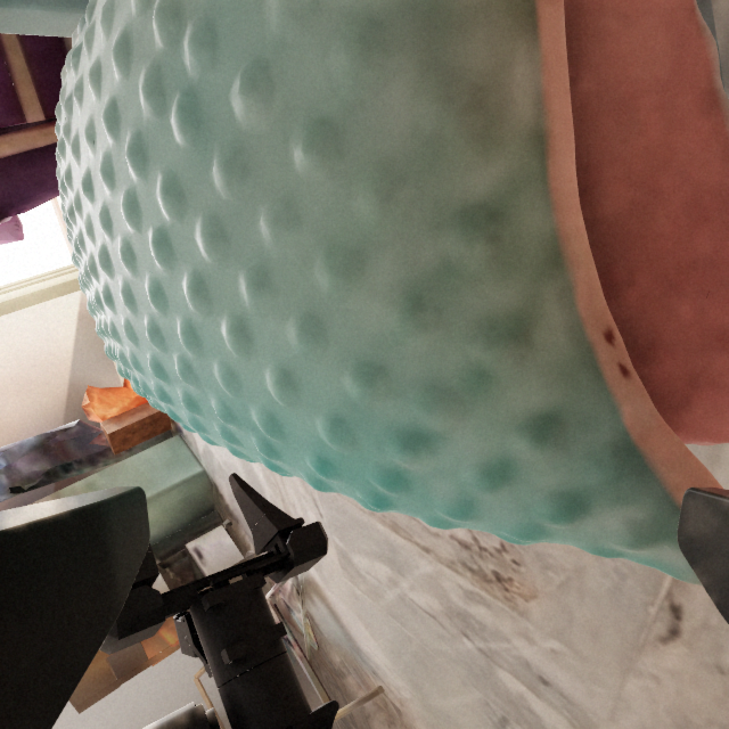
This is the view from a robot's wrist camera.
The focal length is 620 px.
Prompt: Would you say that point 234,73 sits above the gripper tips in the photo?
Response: yes

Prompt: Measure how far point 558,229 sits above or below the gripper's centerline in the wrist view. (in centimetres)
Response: 4.0 centimetres up

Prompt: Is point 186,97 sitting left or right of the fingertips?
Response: left

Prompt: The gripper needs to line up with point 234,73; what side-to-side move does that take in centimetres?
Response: 4.0 centimetres left

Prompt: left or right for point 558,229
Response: right

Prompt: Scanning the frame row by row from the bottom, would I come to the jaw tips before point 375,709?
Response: no

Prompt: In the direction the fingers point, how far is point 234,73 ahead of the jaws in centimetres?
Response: about 7.5 centimetres

